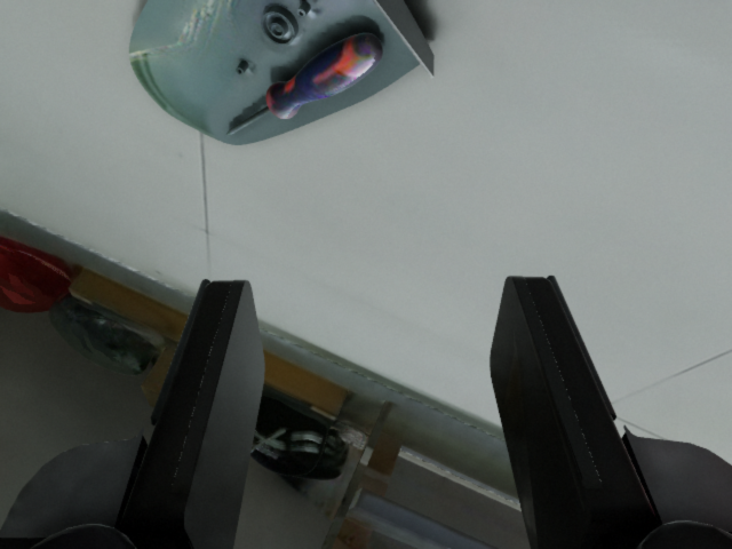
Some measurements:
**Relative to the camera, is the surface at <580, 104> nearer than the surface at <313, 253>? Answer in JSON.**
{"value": true}

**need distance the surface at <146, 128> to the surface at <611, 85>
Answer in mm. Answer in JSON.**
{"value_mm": 486}

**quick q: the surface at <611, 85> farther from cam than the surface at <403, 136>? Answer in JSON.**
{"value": false}

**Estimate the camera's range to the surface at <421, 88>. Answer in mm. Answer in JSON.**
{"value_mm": 422}

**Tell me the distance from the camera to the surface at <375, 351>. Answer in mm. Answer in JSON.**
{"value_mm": 835}

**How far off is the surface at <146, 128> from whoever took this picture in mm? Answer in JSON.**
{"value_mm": 596}

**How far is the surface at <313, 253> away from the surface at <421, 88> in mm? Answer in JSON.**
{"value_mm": 303}

